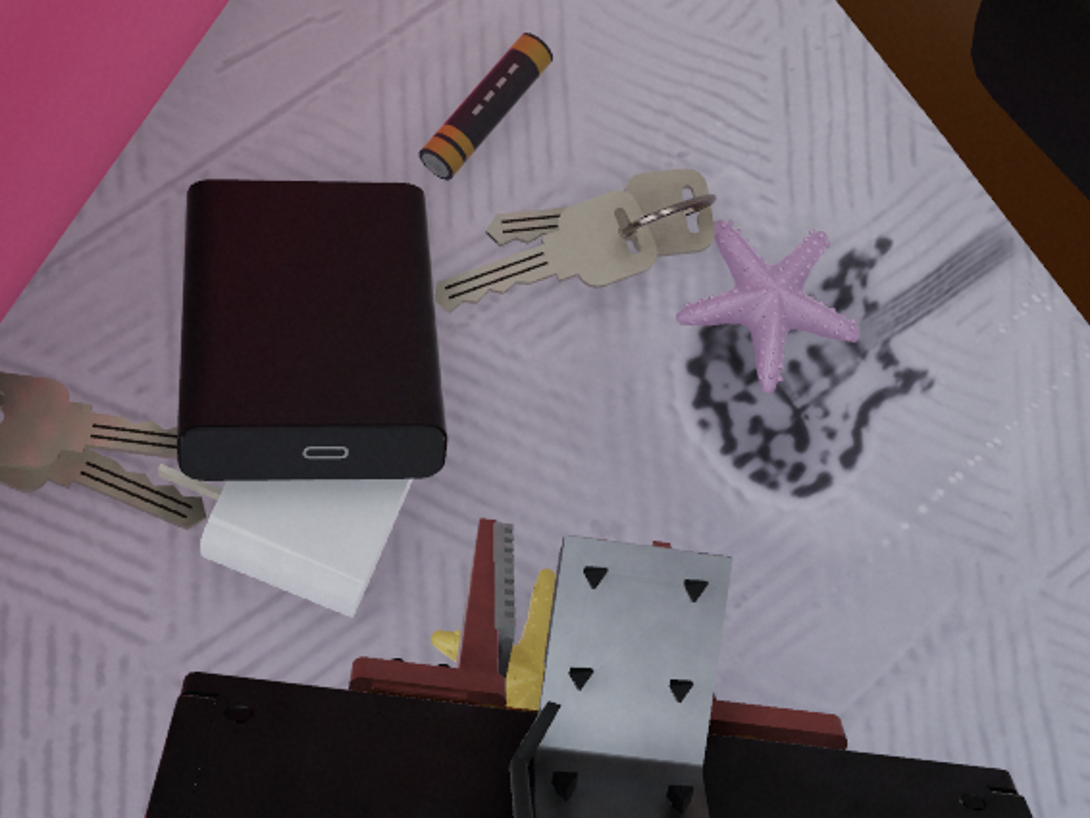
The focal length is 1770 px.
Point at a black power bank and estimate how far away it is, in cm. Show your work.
Position in the image: (316, 322)
Edges: (181, 330), (437, 330)
Apparent size = 437 - 181 = 256 px
Physical size ≈ 5.5 cm
Distance = focal length · physical size / apparent size = 1770 · 5.5 / 256 = 38.0 cm
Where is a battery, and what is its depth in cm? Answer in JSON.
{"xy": [528, 66], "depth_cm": 44.5}
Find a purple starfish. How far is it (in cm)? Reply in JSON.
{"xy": [759, 306], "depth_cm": 43.8}
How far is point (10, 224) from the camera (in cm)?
38.6
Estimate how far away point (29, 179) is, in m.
0.383
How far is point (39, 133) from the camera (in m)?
0.374
